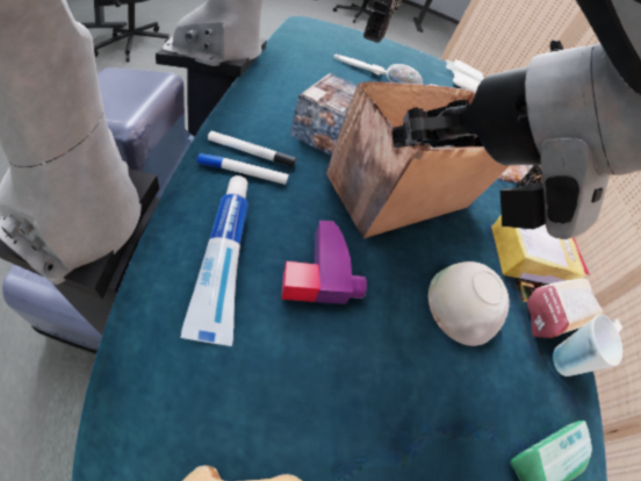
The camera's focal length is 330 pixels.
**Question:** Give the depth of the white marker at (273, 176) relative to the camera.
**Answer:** 0.46 metres

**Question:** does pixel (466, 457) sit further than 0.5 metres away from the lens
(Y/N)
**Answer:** N

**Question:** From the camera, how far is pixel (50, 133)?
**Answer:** 0.20 metres

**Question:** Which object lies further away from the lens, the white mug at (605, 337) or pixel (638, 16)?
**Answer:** The white mug at (605, 337)

